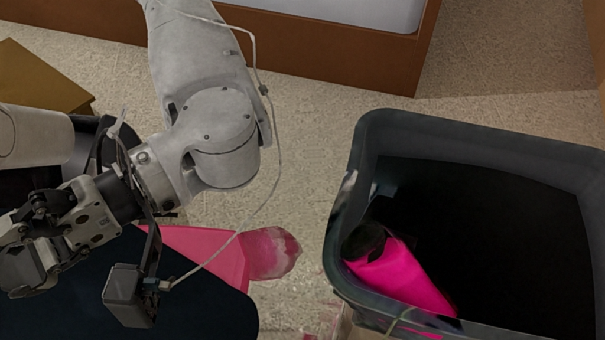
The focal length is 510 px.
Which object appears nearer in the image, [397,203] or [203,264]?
[203,264]

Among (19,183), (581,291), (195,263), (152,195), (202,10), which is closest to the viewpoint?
(152,195)

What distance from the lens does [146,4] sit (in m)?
0.598

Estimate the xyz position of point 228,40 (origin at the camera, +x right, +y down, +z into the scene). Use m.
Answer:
(-0.081, -0.143, 0.558)

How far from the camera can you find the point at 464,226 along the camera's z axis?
0.739m

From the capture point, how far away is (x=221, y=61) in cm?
54.1

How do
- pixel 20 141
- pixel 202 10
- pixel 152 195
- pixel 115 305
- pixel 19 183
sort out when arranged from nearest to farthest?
pixel 115 305 → pixel 152 195 → pixel 202 10 → pixel 20 141 → pixel 19 183

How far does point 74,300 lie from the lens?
0.759 meters

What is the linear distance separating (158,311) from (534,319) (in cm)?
53.1

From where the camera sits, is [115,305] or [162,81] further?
[162,81]

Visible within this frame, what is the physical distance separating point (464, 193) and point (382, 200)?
0.506 ft

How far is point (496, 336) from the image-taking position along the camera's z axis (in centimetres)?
60.1

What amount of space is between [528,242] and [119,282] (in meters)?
0.557

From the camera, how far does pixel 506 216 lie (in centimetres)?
74.5

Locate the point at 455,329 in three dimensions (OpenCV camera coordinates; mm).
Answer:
(183, 192, 606)

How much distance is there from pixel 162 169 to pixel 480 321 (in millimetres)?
459

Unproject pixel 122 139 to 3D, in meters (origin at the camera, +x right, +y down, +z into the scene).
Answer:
(-0.539, -0.093, 1.507)

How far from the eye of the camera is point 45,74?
200.9cm

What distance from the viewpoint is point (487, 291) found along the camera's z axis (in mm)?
685

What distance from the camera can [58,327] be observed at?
2.406ft

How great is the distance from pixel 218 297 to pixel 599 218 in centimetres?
60.7

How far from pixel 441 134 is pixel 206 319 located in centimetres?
47.5
